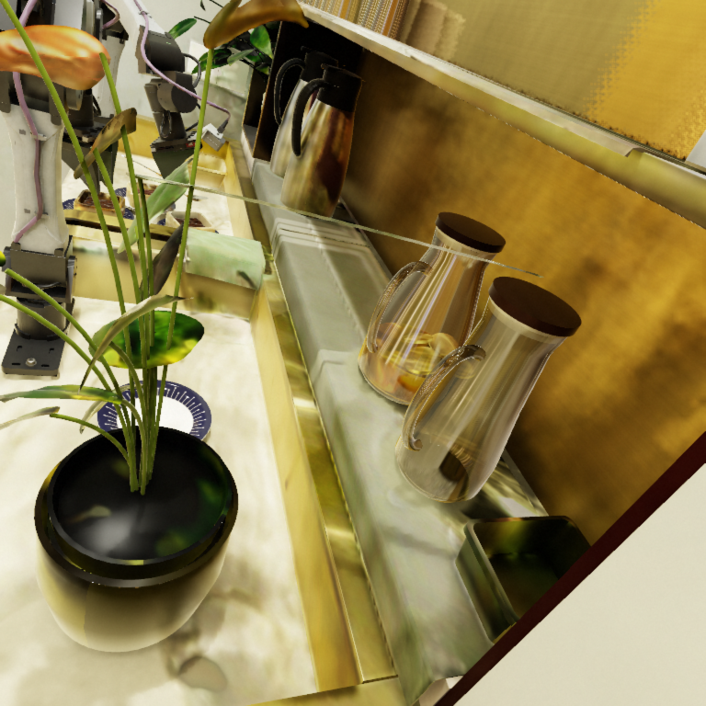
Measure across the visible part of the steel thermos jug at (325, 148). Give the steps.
Physical size ≈ 12.6 cm
Endpoints: (291, 143), (350, 152)
Apparent size = √((350 - 291)² + (152 - 143)²) = 60 px
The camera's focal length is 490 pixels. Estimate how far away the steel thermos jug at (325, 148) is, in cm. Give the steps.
Distance = focal length × physical size / apparent size = 490 × 12.6 / 60 = 102.9 cm
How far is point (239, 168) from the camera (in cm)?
139.1
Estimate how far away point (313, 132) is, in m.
1.005
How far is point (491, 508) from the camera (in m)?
0.540
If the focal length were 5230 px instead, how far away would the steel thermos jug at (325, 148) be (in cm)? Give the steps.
Distance = focal length × physical size / apparent size = 5230 × 12.6 / 60 = 1098.3 cm
